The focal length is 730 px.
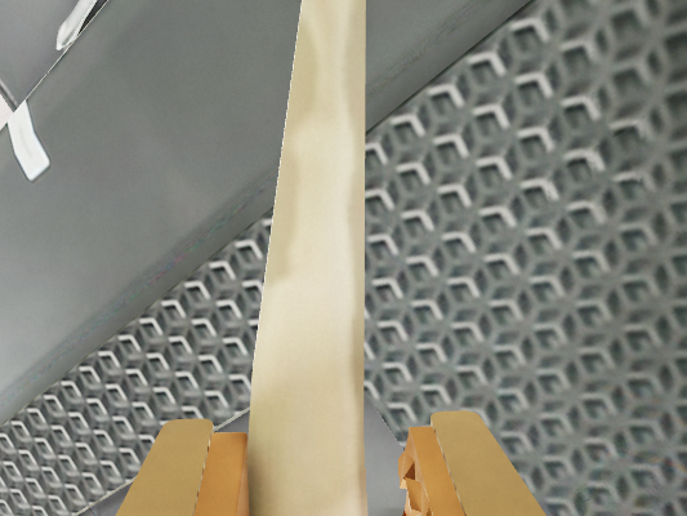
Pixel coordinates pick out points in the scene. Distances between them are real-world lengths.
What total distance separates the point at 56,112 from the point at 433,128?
0.439 feet

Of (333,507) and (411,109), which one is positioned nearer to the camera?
(333,507)

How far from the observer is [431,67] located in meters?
0.17

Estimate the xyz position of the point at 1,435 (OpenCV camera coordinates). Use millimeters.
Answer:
(-97, 50, 206)

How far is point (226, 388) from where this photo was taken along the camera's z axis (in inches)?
6.60

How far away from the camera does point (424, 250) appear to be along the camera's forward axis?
0.14 m

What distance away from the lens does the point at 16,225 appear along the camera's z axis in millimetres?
235

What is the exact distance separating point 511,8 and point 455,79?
0.04m

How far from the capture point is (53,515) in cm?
20.6

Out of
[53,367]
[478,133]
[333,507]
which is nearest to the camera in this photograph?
[333,507]

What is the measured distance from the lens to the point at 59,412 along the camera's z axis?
0.19 metres

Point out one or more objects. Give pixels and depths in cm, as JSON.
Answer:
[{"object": "beige tapered strip", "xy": [317, 279], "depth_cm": 5.8}]

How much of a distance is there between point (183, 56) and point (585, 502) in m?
0.14

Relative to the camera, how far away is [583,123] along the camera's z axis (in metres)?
0.12

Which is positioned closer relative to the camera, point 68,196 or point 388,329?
point 388,329

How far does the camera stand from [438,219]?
136 millimetres

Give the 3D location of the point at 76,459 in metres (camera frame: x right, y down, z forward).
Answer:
(-0.072, 0.054, 0.195)

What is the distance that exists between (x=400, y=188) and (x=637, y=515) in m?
0.07
